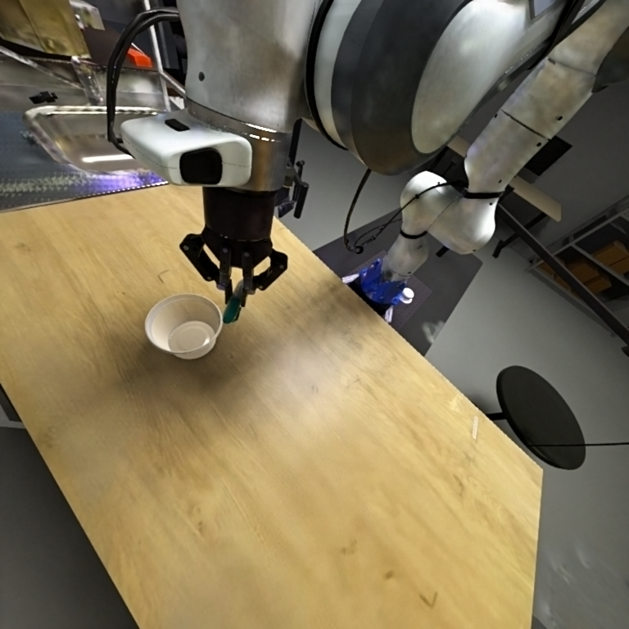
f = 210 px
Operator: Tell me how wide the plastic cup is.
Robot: approx. 4.7 inches
